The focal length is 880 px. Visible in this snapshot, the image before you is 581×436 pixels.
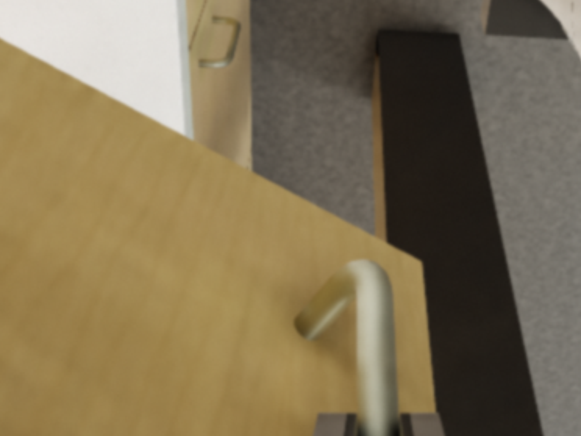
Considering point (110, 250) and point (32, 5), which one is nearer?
point (110, 250)

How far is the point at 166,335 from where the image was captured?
18.4cm

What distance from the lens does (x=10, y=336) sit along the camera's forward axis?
0.16 meters

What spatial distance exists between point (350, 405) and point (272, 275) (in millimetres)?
38

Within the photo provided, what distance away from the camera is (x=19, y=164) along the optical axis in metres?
0.20

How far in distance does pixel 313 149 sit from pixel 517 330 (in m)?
0.80

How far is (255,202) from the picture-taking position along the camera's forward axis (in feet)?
0.77

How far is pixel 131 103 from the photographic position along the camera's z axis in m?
0.61

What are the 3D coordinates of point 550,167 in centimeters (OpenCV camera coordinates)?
(49.5, -9.5, 164.2)

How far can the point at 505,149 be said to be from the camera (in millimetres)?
1623

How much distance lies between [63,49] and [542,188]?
49.39 inches

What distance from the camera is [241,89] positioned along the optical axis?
1.29 metres

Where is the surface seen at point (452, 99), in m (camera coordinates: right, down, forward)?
(0.243, -0.179, 1.307)

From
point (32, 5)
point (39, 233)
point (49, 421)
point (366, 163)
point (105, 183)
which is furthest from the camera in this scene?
point (366, 163)

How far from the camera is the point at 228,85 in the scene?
3.705 ft

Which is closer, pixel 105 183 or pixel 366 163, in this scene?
pixel 105 183

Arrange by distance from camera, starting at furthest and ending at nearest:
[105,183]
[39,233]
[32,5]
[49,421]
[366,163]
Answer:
[366,163], [32,5], [105,183], [39,233], [49,421]

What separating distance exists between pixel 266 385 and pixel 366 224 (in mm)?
1569

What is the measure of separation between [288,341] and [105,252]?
0.150 feet

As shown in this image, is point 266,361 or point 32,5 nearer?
point 266,361

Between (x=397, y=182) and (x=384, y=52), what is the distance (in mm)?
367

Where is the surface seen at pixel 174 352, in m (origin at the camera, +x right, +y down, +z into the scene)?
(-0.024, 0.027, 0.182)

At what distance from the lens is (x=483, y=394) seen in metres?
0.85
